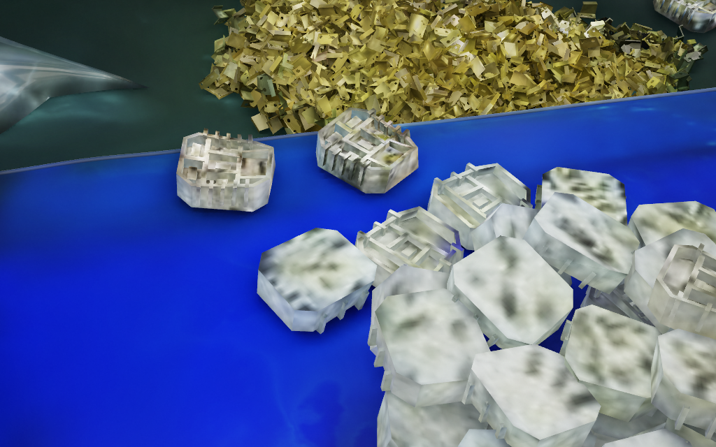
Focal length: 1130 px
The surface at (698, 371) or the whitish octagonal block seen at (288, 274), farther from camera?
The whitish octagonal block seen at (288, 274).
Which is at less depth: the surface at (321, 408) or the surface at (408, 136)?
The surface at (321, 408).
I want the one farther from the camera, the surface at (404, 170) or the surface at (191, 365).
The surface at (404, 170).
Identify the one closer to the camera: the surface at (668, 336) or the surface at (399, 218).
The surface at (668, 336).
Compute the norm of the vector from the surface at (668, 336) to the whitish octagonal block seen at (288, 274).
Approximately 16.5 cm.
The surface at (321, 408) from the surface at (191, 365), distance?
Approximately 5.9 cm.
